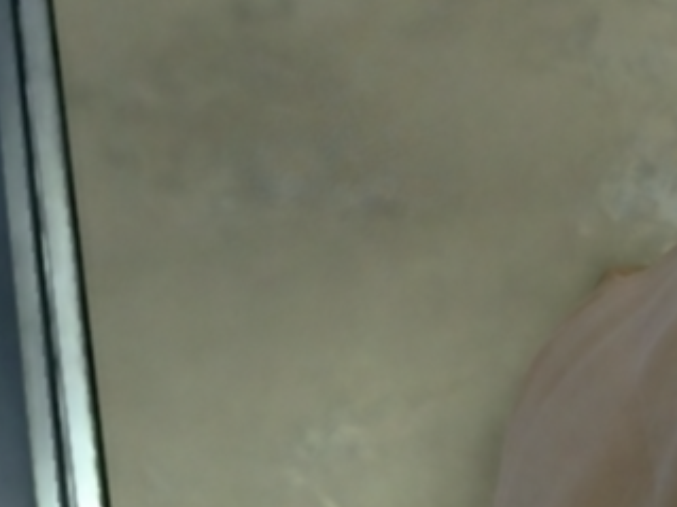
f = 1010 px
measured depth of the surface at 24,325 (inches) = 17
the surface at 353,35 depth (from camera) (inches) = 16
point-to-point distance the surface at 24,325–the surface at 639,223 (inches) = 10
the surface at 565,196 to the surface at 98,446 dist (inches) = 8
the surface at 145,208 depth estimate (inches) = 15
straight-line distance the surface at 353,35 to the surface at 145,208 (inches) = 4
